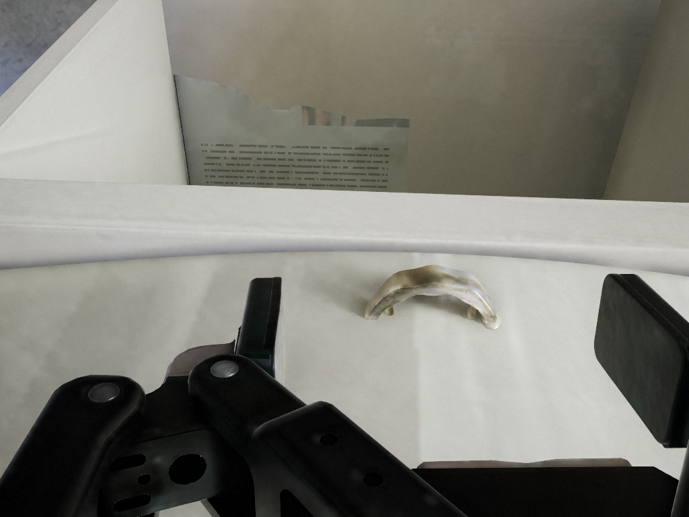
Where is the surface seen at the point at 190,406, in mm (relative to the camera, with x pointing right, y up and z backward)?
(-25, -24, -114)

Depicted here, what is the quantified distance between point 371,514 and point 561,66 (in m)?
0.594

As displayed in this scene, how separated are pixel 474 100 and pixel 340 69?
124mm

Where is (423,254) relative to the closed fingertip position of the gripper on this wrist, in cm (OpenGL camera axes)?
(0.8, 1.1, -10.0)

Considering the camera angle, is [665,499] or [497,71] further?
[497,71]

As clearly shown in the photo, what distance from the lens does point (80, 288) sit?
26.8cm

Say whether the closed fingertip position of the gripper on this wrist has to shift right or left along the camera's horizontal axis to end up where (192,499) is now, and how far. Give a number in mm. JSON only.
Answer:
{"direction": "left", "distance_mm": 47}

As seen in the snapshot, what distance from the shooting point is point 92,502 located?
9.2 centimetres

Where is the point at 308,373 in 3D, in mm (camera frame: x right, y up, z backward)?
(-11, -37, -222)

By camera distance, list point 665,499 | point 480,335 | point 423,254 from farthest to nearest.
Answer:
point 423,254, point 480,335, point 665,499

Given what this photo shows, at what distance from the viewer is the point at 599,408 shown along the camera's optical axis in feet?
0.703

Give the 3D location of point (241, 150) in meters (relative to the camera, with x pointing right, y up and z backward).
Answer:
(-0.099, 0.104, -0.671)

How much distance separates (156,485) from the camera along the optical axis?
110mm

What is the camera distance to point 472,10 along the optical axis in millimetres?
580

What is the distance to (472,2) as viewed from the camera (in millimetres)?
576

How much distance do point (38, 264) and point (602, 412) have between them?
221mm

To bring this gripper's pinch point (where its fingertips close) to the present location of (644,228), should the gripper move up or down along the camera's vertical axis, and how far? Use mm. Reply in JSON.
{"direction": "up", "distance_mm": 21}

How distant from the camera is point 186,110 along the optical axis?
2.123 feet

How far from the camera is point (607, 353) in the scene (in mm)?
159

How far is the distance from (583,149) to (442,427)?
1.690ft

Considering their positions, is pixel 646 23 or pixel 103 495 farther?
pixel 646 23

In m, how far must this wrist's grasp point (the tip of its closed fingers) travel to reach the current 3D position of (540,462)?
0.075

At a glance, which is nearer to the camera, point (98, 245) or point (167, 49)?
point (98, 245)

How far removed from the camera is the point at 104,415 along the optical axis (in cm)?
10.3

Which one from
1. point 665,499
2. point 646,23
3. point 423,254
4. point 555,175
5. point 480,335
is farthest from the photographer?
point 555,175

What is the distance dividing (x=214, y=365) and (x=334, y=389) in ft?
0.351

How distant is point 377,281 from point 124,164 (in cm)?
32.2
